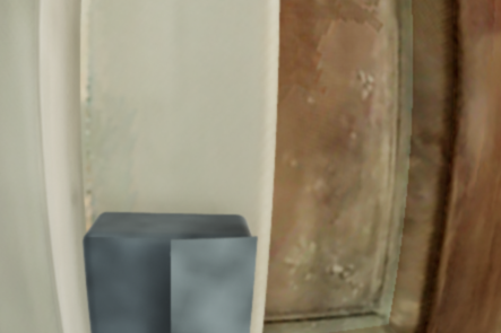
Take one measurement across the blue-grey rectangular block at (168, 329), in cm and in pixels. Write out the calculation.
True size ≈ 5.1 cm
Edges: (90, 328), (249, 331)
Size in pixels = sqrt((249 - 90)^2 + (331 - 328)^2) = 159 px
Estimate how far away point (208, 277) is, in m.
0.122
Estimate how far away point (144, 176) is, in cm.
14.3
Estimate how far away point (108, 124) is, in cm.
13.8
